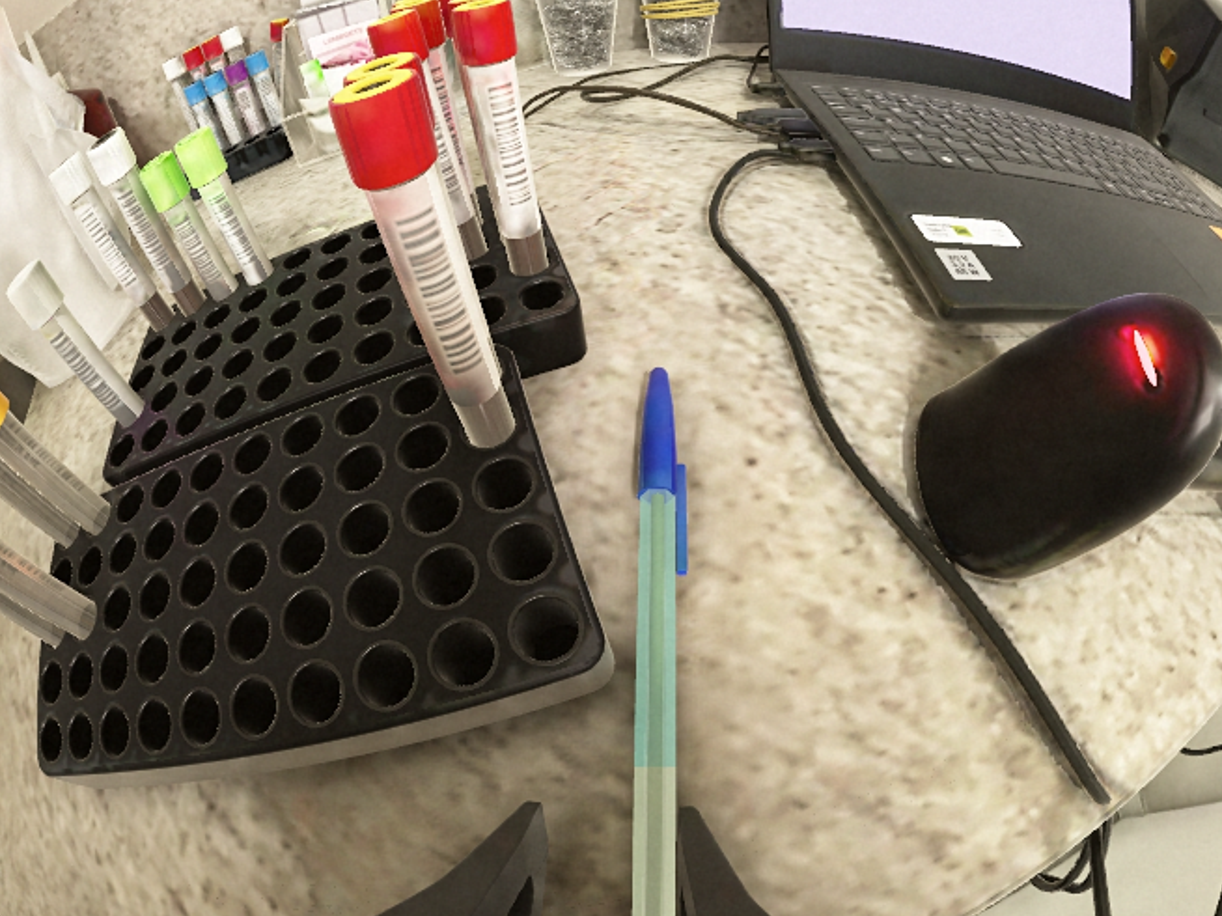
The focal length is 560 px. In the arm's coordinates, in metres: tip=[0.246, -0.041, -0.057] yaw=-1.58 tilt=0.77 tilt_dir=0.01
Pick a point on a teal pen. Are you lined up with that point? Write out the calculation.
Teal pen: pixel (653, 553)
Where the gripper would land if it went straight down: (618, 821)
Gap right in the picture ≈ 0.007 m
Gap up in the picture ≈ 0.062 m
Picture right, in the arm's axes = (cos(yaw), sin(yaw)) = (cos(-1.58), sin(-1.58)) = (-0.009, -1.000)
Picture up, in the arm's axes = (-sin(yaw), cos(yaw)) = (1.000, -0.009)
Move = gap right * picture right + gap up * picture up = 0.007 * (-0.009, -1.000) + 0.062 * (1.000, -0.009) = (0.062, -0.008) m
New position = tip + move = (0.246, -0.041) + (0.062, -0.008) = (0.308, -0.049) m
Distance to move = sqrt(0.062^2 + (-0.008)^2) = 0.063 m
Lined up (within 0.02 m)? 0.063 >= 0.02, so no
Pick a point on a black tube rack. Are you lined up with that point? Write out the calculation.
Black tube rack: pixel (308, 555)
Where the gripper would land if it went straight down: (618, 821)
Gap right in the picture ≈ -0.083 m
Gap up in the picture ≈ 0.056 m
Picture right, in the arm's axes = (cos(yaw), sin(yaw)) = (cos(-1.58), sin(-1.58)) = (-0.009, -1.000)
Picture up, in the arm's axes = (-sin(yaw), cos(yaw)) = (1.000, -0.009)
Move = gap right * picture right + gap up * picture up = -0.083 * (-0.009, -1.000) + 0.056 * (1.000, -0.009) = (0.057, 0.082) m
New position = tip + move = (0.246, -0.041) + (0.057, 0.082) = (0.303, 0.041) m
Distance to move = sqrt(0.057^2 + 0.082^2) = 0.100 m
Lined up (within 0.02 m)? 0.100 >= 0.02, so no
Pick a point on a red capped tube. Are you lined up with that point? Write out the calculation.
Red capped tube: pixel (446, 308)
Where the gripper would land if it went straight down: (618, 821)
Gap right in the picture ≈ -0.030 m
Gap up in the picture ≈ 0.085 m
Picture right, in the arm's axes = (cos(yaw), sin(yaw)) = (cos(-1.58), sin(-1.58)) = (-0.009, -1.000)
Picture up, in the arm's axes = (-sin(yaw), cos(yaw)) = (1.000, -0.009)
Move = gap right * picture right + gap up * picture up = -0.030 * (-0.009, -1.000) + 0.085 * (1.000, -0.009) = (0.085, 0.029) m
New position = tip + move = (0.246, -0.041) + (0.085, 0.029) = (0.331, -0.012) m
Distance to move = sqrt(0.085^2 + 0.029^2) = 0.090 m
Lined up (within 0.02 m)? 0.090 >= 0.02, so no
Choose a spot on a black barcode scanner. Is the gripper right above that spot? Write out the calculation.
Black barcode scanner: pixel (1043, 480)
Where the gripper would land if it went straight down: (618, 821)
Gap right in the picture ≈ 0.099 m
Gap up in the picture ≈ 0.064 m
Picture right, in the arm's axes = (cos(yaw), sin(yaw)) = (cos(-1.58), sin(-1.58)) = (-0.009, -1.000)
Picture up, in the arm's axes = (-sin(yaw), cos(yaw)) = (1.000, -0.009)
Move = gap right * picture right + gap up * picture up = 0.099 * (-0.009, -1.000) + 0.064 * (1.000, -0.009) = (0.063, -0.100) m
New position = tip + move = (0.246, -0.041) + (0.063, -0.100) = (0.309, -0.141) m
Distance to move = sqrt(0.063^2 + (-0.100)^2) = 0.118 m
Lined up (within 0.02 m)? 0.118 >= 0.02, so no
